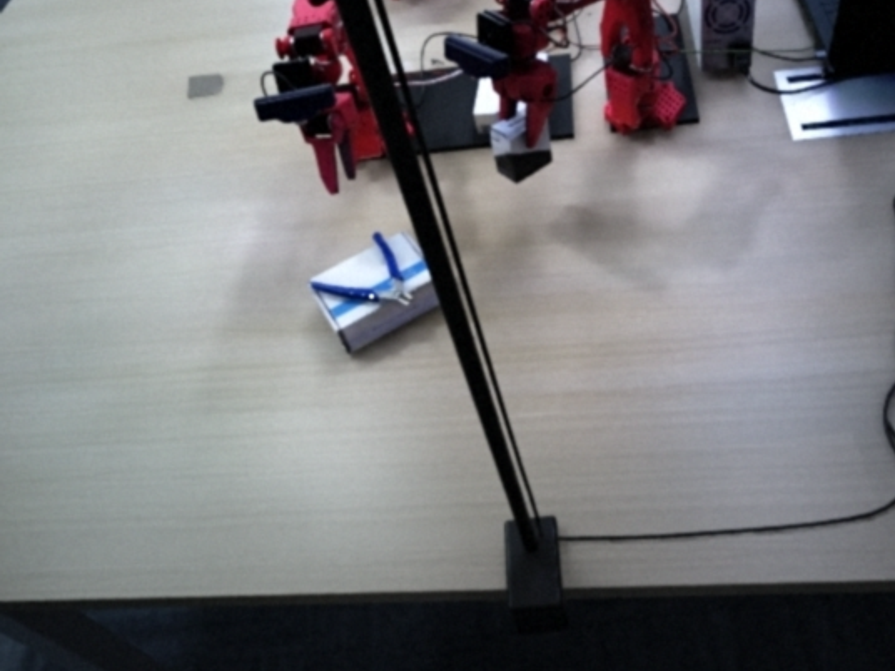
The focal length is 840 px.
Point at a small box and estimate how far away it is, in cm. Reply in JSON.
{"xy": [518, 164], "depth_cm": 98.0}
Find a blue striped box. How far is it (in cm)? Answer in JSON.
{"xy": [369, 271], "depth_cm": 98.3}
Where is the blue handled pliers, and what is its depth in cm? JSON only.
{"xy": [328, 287], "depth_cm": 96.2}
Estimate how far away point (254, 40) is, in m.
1.420
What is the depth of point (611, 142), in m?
1.135
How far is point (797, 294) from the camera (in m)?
0.934
